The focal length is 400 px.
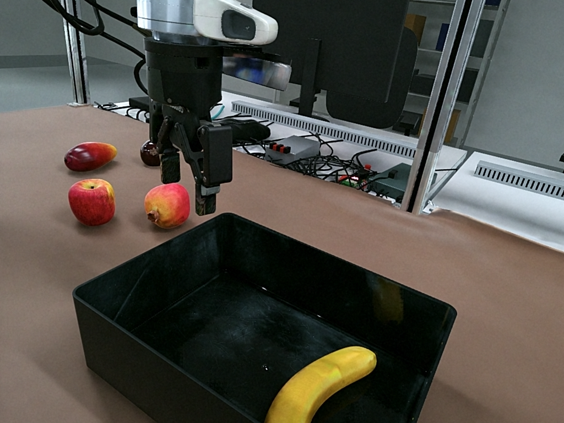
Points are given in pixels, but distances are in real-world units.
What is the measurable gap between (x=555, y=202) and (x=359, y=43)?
0.784 m

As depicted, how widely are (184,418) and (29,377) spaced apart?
0.615 feet

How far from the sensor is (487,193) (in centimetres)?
106.9

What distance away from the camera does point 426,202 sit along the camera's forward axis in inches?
41.33

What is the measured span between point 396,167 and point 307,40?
2.150ft

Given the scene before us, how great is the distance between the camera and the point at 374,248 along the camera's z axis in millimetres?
716

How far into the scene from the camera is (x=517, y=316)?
58.2 cm

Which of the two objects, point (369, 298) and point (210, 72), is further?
point (369, 298)

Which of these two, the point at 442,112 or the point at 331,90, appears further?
the point at 331,90

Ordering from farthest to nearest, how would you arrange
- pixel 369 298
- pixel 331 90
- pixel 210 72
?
pixel 331 90, pixel 369 298, pixel 210 72

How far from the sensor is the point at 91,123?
1.207 meters

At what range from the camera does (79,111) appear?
4.286 ft

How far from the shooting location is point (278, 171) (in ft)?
3.291

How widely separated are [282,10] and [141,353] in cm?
143.7

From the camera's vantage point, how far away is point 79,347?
1.465ft

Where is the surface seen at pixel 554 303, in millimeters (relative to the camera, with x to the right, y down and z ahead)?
(427, 143, 623)

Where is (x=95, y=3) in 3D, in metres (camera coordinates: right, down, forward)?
(-0.187, -0.209, 0.399)
